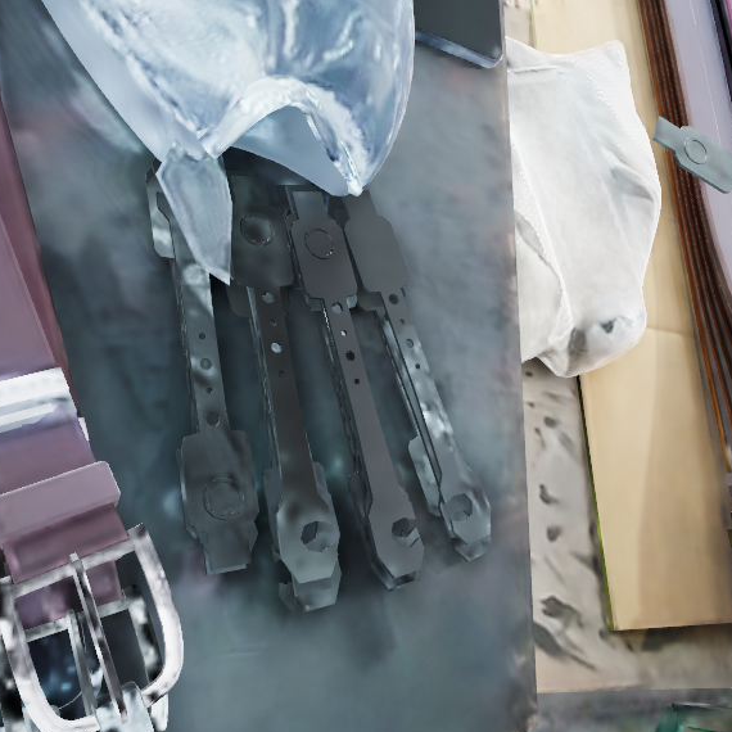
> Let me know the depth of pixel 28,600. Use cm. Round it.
approx. 23 centimeters
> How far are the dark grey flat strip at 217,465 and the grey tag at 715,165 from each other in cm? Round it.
approx. 31 centimeters
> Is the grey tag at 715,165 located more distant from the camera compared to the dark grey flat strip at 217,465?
yes
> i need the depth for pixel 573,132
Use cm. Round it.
approx. 49 centimeters
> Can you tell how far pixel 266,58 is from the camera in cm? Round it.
approx. 27 centimeters
